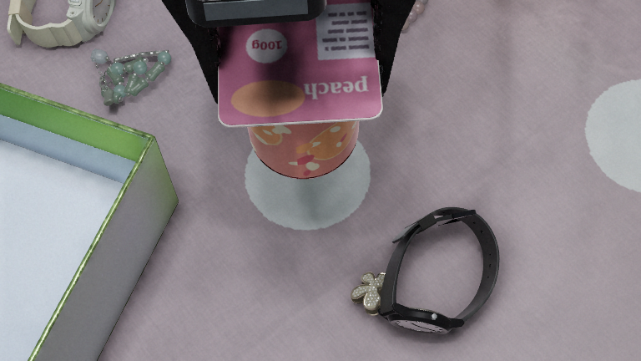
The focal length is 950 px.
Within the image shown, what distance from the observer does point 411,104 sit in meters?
0.56

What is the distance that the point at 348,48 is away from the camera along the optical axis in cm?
37.2

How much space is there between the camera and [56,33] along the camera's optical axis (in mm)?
574

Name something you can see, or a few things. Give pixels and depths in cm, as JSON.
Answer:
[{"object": "green beaded chain", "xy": [140, 67], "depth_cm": 56.1}, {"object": "cream watch", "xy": [86, 26], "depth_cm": 57.5}, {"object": "black wristwatch", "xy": [390, 307], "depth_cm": 47.3}]

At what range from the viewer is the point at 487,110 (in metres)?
0.56

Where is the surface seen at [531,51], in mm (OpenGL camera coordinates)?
(127, 78, -575)

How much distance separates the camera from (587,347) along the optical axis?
0.49 m

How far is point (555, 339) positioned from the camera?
49.3 cm

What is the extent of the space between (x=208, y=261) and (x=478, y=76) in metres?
0.19

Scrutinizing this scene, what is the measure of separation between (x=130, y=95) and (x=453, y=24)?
7.90 inches

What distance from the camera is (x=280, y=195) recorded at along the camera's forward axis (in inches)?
21.11

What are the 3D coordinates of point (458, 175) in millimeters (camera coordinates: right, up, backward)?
(78, 3, -538)

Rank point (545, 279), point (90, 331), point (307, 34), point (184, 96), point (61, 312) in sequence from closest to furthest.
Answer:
1. point (307, 34)
2. point (61, 312)
3. point (90, 331)
4. point (545, 279)
5. point (184, 96)

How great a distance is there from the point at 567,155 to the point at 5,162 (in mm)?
322

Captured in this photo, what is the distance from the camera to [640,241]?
51.7 centimetres

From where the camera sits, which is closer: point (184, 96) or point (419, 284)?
point (419, 284)

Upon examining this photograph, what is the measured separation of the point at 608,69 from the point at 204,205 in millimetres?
252

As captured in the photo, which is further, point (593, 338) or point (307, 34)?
point (593, 338)
